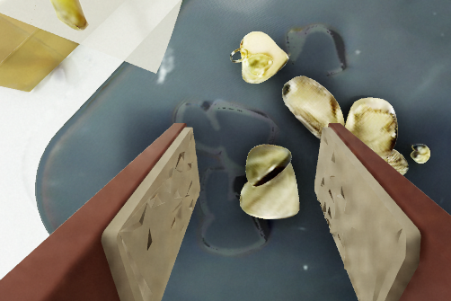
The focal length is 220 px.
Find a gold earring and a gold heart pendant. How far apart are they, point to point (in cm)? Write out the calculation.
Gold earring: at (277, 196), depth ≈ 9.0 cm
Gold heart pendant: at (263, 58), depth ≈ 8.8 cm
Offset across the image ≈ 5.6 cm
Depth offset = 9.0 - 8.8 = 0.2 cm
Total distance = √(offset across the image² + depth offset²) = √(5.6² + 0.2²) = 5.6 cm
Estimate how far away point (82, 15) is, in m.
0.081
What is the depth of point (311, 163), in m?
0.093
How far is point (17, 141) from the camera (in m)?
0.124
